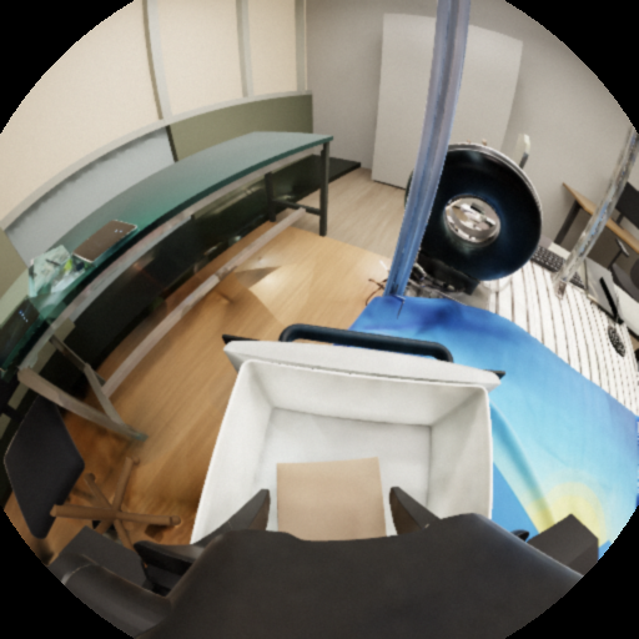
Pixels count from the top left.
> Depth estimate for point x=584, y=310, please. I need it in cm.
Approximately 41.1 cm.
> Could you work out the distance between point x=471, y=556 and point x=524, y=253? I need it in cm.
Approximately 44.3 cm.
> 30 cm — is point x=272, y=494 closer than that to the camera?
Yes.
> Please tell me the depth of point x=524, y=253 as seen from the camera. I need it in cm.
Approximately 30.3 cm.
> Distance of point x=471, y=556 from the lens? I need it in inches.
Approximately 0.6 in.
